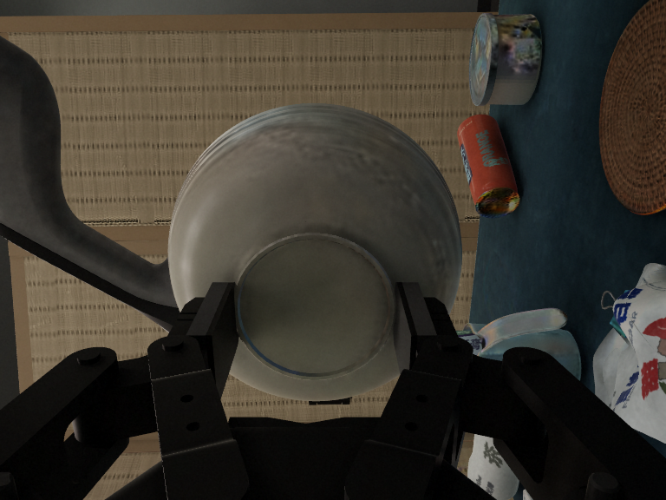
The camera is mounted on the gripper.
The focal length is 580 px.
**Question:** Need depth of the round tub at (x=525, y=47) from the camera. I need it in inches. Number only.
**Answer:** 25.4

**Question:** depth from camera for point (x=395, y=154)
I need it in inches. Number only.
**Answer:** 7.6

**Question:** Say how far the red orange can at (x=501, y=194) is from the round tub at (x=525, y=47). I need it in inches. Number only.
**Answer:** 6.8

